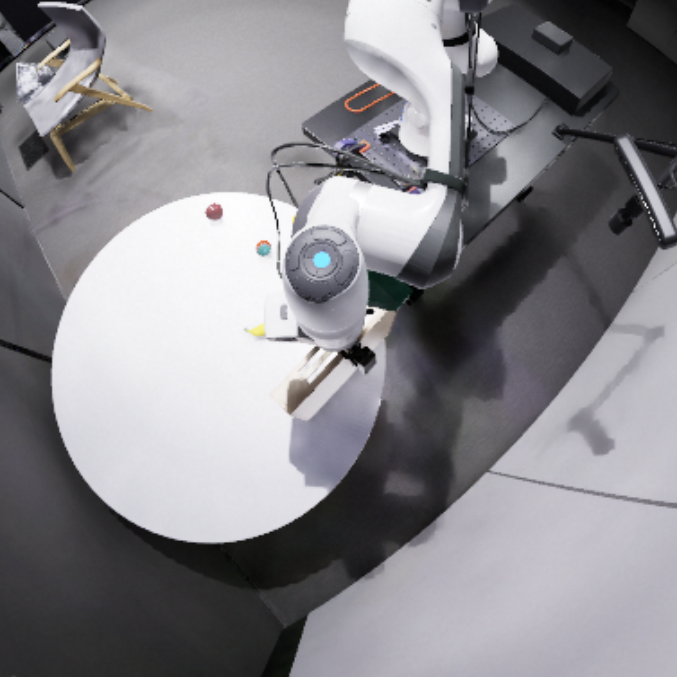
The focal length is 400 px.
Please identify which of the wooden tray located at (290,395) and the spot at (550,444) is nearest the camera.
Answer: That would be the wooden tray located at (290,395).
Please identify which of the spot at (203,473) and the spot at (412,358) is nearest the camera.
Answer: That would be the spot at (203,473).
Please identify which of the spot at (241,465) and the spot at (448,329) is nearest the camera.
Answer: That would be the spot at (241,465).
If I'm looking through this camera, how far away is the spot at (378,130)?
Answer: 101.4cm.
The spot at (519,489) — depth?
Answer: 115.3cm, roughly.
